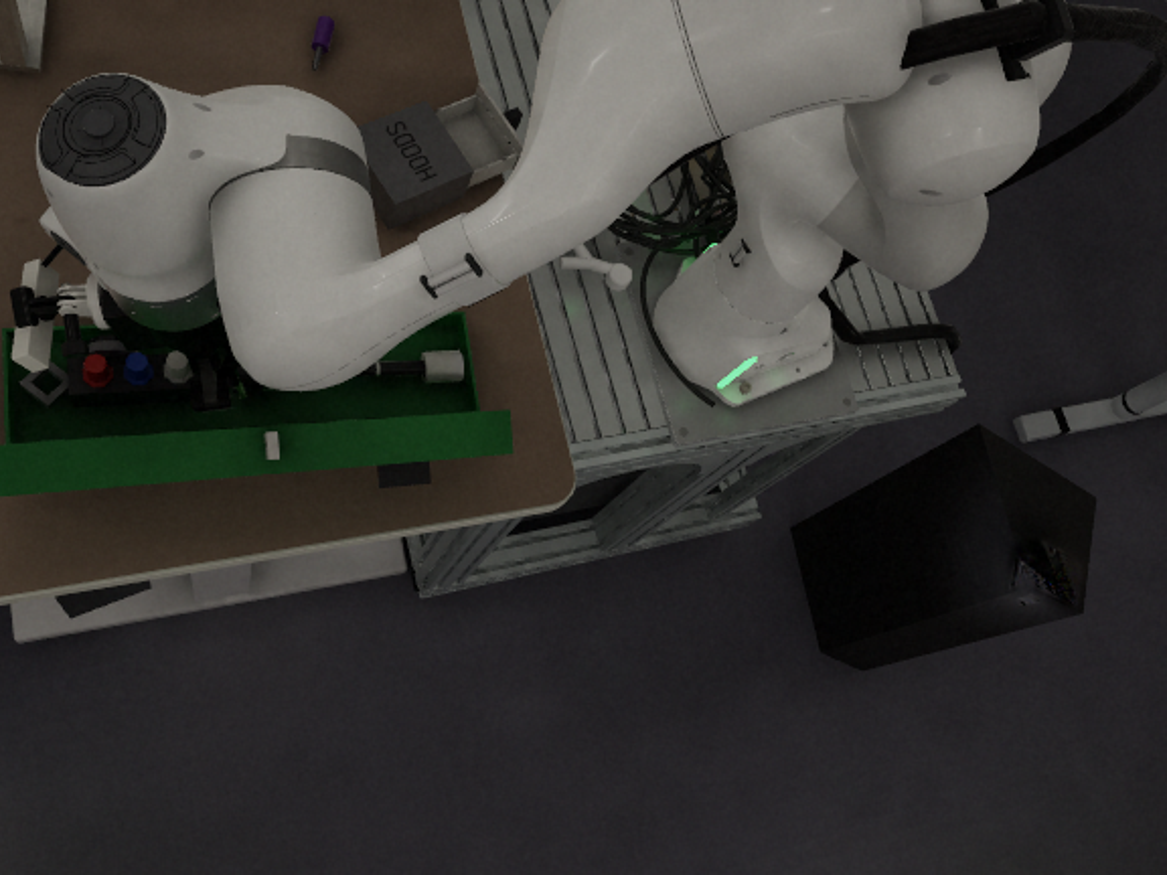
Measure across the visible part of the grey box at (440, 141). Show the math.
True size ≈ 9.6 cm
Edges: (425, 101), (462, 198)
Size in the image = √((462 − 425)² + (198 − 101)²) = 104 px
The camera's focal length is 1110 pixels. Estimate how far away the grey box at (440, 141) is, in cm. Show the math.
Depth = focal length × true size / size in the image = 1110 × 9.6 / 104 = 102.5 cm
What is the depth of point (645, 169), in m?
0.608
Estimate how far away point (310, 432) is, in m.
0.838
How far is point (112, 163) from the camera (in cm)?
58.3
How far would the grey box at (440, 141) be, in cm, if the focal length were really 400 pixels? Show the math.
Depth = focal length × true size / size in the image = 400 × 9.6 / 104 = 36.9 cm
